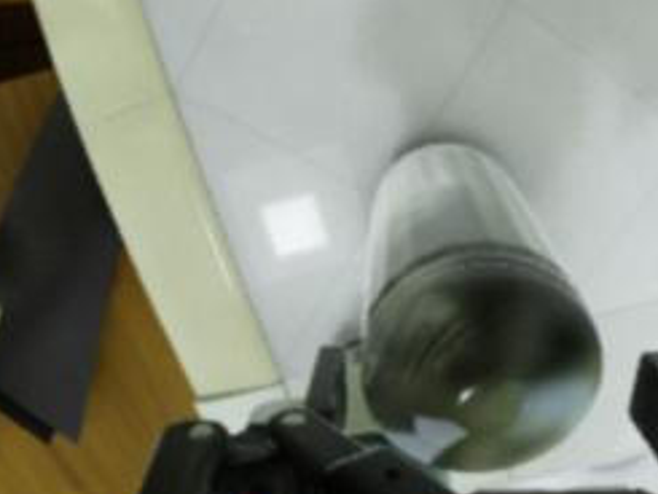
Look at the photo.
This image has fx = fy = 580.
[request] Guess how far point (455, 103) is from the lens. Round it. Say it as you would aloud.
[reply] Twenty-five centimetres.
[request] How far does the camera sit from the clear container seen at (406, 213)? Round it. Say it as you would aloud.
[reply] Nineteen centimetres.
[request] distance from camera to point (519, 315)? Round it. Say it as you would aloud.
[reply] Fourteen centimetres.
